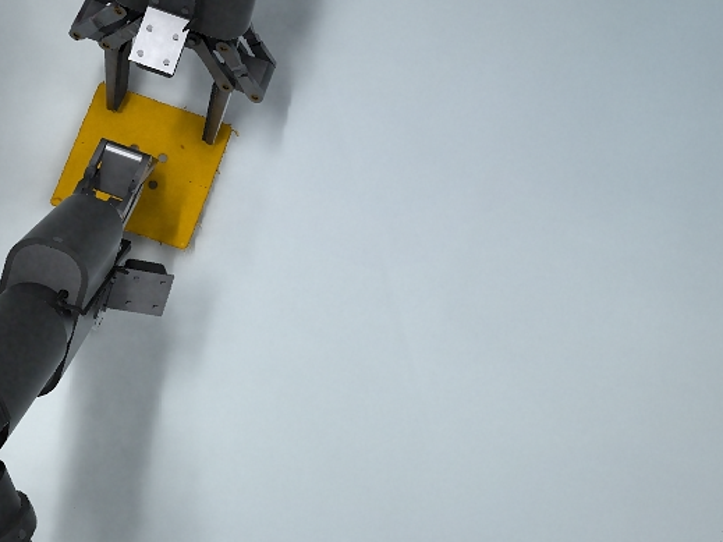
Compute the depth of point (691, 187) in camera coordinates. Roughly 89.9 centimeters
How much distance separates the camera from point (298, 323)? Roughly 86.0 centimeters
Point (301, 225) from point (691, 187), distance? Roughly 28.0 centimeters
How far from the camera would you say point (567, 102) is? Roughly 89.7 centimeters
Distance of point (719, 422) from camera < 42 centimeters? (yes/no) No
Let me know the depth of point (14, 470). Roughly 83.1 centimeters
For this image, determine the depth of point (301, 225). Roughly 86.8 centimeters
